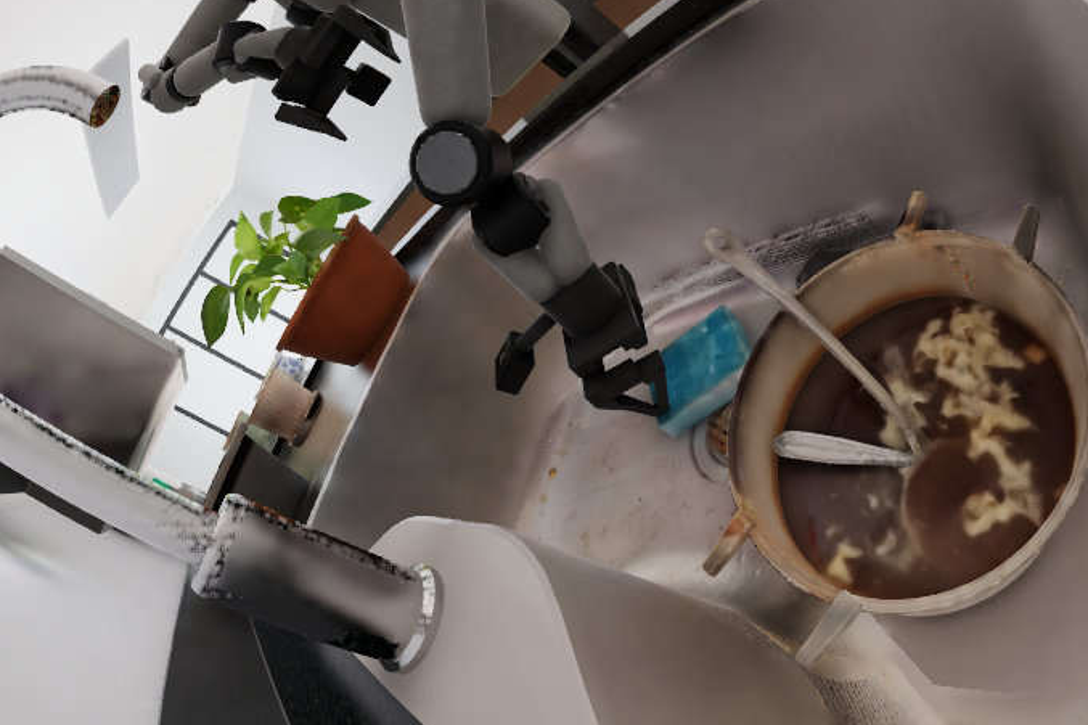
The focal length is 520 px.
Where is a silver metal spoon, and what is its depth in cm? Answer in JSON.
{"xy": [831, 449], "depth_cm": 26.5}
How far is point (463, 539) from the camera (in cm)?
22.6
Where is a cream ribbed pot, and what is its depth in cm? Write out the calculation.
Pixel: (288, 399)
Edge pixels: (273, 433), (300, 384)
Apparent size = sqrt((300 - 273)**2 + (433 - 384)**2) = 56 px
Real size ~ 8.9 cm
Distance from the camera = focal length * real size / apparent size = 520 * 8.9 / 56 = 82.6 cm
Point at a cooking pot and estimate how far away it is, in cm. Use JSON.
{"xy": [998, 417], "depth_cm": 17.9}
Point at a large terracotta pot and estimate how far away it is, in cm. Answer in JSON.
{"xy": [359, 286], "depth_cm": 59.8}
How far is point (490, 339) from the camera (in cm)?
61.8
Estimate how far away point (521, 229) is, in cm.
36.1
